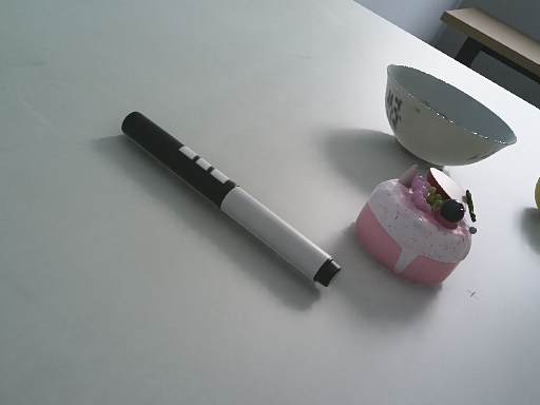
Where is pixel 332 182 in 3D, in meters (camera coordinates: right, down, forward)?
(0.044, -0.014, 0.410)

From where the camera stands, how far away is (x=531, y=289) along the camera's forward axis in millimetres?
409

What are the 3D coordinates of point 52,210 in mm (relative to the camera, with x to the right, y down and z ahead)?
(-97, 4, 262)

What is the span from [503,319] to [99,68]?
0.308m

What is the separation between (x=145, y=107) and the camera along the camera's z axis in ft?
1.250

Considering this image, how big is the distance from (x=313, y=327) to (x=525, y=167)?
47.9 cm

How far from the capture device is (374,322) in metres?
0.299

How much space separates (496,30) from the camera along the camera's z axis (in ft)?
6.421

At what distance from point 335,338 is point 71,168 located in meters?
0.154

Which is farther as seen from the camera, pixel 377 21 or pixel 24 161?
pixel 377 21

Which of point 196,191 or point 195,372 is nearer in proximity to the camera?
point 195,372

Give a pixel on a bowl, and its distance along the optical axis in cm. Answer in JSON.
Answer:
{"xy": [424, 117], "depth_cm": 46.9}

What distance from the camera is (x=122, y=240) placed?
266 mm

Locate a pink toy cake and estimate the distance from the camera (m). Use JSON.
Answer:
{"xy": [404, 240], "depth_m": 0.333}

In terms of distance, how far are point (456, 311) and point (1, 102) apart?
0.279 metres

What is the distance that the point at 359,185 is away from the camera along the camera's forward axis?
426 millimetres

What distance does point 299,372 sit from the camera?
0.247 meters

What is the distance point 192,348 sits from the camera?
232 mm
